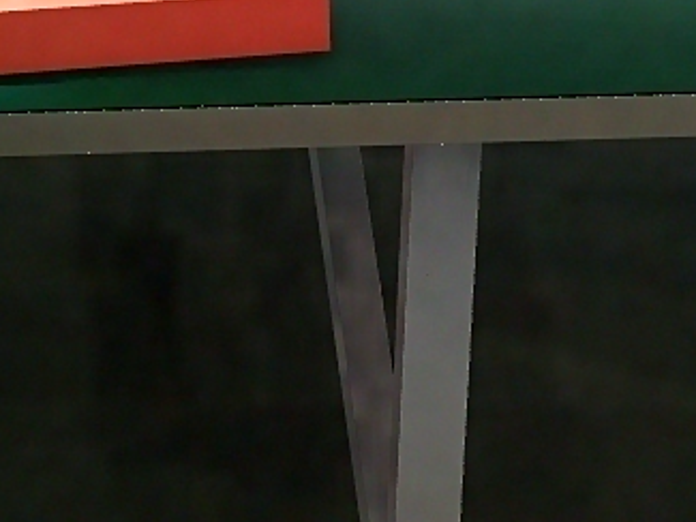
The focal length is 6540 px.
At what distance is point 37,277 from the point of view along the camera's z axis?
4.660 m

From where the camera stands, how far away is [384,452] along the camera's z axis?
422.7cm

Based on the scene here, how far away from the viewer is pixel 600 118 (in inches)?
142.34

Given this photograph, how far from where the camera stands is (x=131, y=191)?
4.741m

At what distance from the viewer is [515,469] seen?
4511 mm

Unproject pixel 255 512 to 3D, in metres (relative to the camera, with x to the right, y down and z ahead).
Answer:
(-0.063, 0.172, 4.467)

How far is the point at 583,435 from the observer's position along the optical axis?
14.902 feet

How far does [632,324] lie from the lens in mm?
4640

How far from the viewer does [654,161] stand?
4.789 metres

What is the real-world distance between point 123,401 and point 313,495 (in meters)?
0.164

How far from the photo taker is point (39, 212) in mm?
4718

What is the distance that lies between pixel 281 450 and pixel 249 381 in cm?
7.7

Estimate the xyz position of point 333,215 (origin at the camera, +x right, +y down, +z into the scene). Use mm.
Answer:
(-10, -31, 4419)

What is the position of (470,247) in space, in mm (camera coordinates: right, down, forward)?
(71, -8, 3819)
